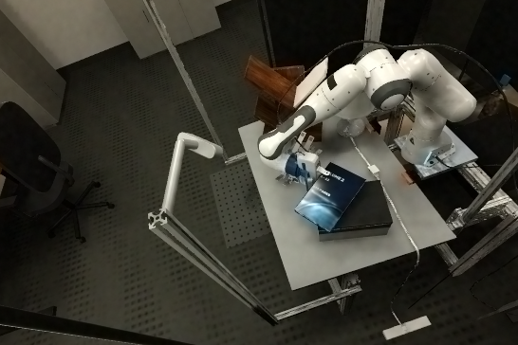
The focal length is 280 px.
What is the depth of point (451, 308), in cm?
161.1
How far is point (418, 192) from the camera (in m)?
1.110
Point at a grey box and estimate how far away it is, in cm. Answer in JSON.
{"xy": [370, 222], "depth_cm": 97.3}
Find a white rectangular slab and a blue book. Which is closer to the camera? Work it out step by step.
White rectangular slab: pixel (313, 77), depth ≈ 113.5 cm
Blue book: pixel (328, 210), depth ≈ 99.1 cm
Compare the depths: 99.1 < 113.5
Answer: blue book
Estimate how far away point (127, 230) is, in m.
2.421
